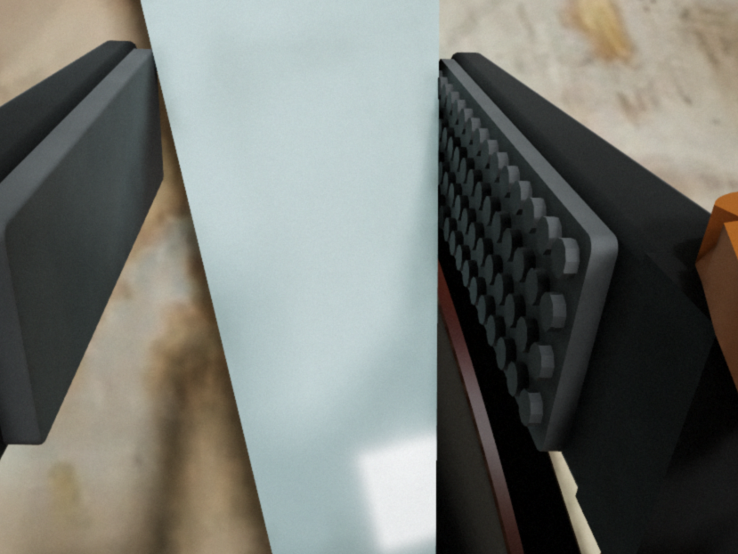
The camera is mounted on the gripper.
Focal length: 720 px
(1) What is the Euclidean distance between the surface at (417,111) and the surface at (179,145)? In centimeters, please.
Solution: 3.4 centimeters
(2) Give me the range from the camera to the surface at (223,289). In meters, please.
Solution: 0.094 meters
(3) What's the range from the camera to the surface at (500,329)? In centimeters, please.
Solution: 7.3 centimeters
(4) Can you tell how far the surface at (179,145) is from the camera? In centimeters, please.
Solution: 9.7 centimeters
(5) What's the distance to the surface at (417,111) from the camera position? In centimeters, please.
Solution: 10.2 centimeters
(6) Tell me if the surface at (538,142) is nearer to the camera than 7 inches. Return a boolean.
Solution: True
